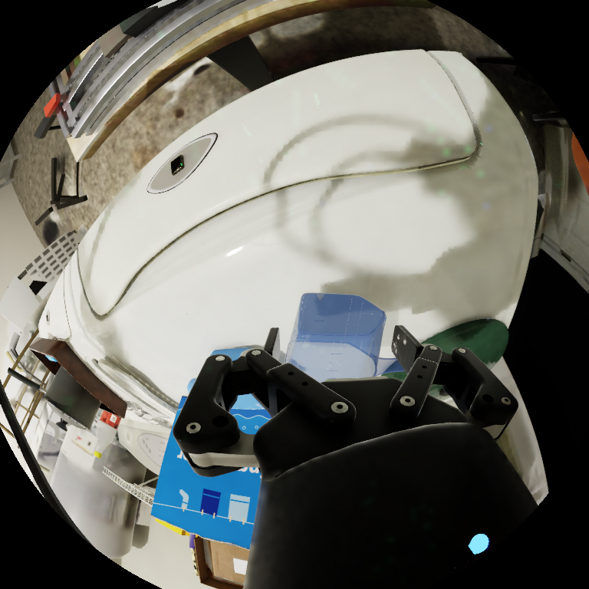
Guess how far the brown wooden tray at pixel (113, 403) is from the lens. about 43.5 centimetres
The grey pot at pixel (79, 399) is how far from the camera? about 36.4 centimetres
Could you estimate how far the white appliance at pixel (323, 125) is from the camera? about 13.4 centimetres
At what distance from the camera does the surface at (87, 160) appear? about 82.9 centimetres
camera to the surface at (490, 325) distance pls about 19.9 centimetres
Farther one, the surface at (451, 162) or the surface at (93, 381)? the surface at (93, 381)
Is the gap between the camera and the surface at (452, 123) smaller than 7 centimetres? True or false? false
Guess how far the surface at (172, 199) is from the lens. about 17.6 centimetres
